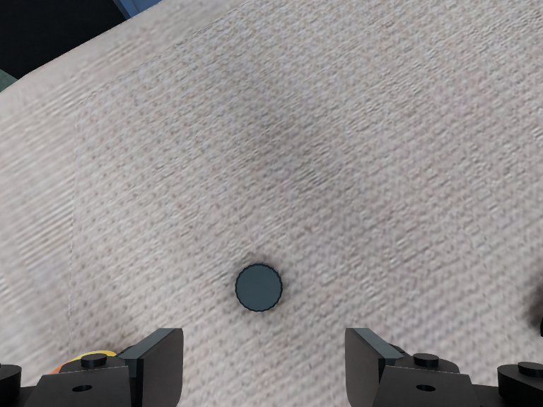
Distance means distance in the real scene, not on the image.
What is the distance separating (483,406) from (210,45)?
26.7cm

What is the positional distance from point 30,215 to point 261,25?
0.695 feet

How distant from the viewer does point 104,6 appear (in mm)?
405

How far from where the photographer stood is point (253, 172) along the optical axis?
26.4 centimetres

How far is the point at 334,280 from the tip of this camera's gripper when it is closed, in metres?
0.145

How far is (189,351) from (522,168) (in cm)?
25.8

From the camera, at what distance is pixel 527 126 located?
263 millimetres

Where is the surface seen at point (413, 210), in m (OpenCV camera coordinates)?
(0.097, 0.005, 0.259)

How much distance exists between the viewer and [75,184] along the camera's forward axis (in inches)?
10.48

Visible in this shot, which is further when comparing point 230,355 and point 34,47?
point 34,47

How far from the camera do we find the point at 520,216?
0.845 feet

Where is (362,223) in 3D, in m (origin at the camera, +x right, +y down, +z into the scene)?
(0.062, 0.014, 0.259)

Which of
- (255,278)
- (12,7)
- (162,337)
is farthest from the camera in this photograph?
(12,7)

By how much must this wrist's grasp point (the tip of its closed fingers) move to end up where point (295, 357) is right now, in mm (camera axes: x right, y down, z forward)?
(18, 53, 134)

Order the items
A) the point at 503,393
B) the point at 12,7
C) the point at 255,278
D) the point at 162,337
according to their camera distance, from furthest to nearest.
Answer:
the point at 12,7, the point at 255,278, the point at 162,337, the point at 503,393

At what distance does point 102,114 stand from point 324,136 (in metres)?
0.159

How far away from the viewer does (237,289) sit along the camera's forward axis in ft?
0.796

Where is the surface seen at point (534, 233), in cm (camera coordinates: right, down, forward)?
(17.7, 2.0, 25.6)

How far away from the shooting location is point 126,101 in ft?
0.889

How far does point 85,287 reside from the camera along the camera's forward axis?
0.851 feet

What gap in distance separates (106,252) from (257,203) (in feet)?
0.357

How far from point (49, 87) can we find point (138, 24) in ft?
0.257

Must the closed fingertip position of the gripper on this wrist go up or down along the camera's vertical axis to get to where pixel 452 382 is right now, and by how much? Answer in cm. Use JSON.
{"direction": "up", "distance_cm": 2.5}

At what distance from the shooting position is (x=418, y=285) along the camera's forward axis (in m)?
0.255

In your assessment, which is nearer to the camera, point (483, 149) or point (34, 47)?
point (483, 149)

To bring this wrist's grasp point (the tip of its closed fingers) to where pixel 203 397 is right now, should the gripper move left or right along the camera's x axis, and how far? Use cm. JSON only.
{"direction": "left", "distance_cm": 4.2}

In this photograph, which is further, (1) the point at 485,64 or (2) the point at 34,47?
(2) the point at 34,47
